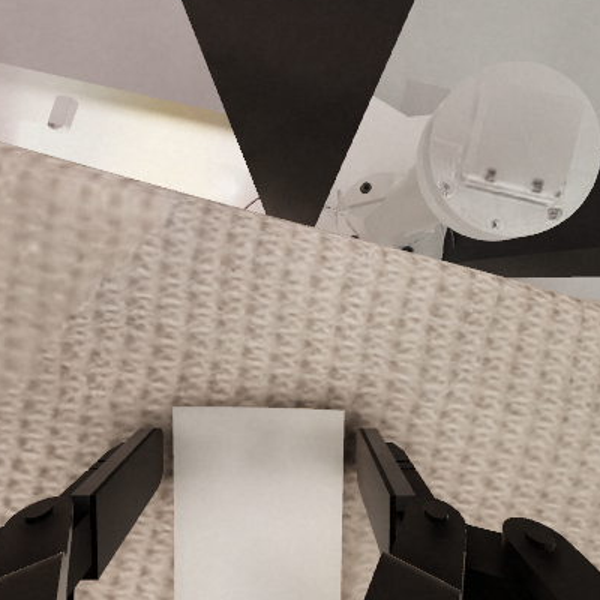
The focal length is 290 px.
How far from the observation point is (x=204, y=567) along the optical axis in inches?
4.57

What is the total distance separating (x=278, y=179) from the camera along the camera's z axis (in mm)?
480

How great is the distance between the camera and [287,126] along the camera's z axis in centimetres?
30.4

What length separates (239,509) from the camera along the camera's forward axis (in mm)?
115

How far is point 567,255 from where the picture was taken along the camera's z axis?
0.47 meters

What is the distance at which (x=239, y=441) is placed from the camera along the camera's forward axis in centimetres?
11.2

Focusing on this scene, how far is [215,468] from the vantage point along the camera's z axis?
0.11m

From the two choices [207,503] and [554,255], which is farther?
[554,255]

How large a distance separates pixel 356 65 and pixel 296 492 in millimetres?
253

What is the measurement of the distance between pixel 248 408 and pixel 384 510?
5.4 cm

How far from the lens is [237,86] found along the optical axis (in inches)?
10.10

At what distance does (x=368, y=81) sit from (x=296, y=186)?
11.46 inches

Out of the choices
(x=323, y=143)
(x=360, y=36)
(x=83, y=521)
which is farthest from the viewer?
(x=323, y=143)

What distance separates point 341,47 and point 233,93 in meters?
0.13

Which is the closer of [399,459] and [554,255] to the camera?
[399,459]

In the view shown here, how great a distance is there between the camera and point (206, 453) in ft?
0.37

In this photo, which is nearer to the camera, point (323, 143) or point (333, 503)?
point (333, 503)

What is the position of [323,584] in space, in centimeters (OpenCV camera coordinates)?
(0.8, 10.9, 11.7)

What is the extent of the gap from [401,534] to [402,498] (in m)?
0.01

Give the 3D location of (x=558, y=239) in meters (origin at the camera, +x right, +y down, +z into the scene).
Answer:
(0.399, -0.096, 0.464)

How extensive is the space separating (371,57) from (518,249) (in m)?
0.50

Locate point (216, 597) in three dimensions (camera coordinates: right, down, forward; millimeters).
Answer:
(-33, 115, 117)

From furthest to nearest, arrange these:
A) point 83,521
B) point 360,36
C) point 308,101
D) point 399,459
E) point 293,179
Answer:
point 293,179 > point 308,101 > point 360,36 > point 399,459 > point 83,521
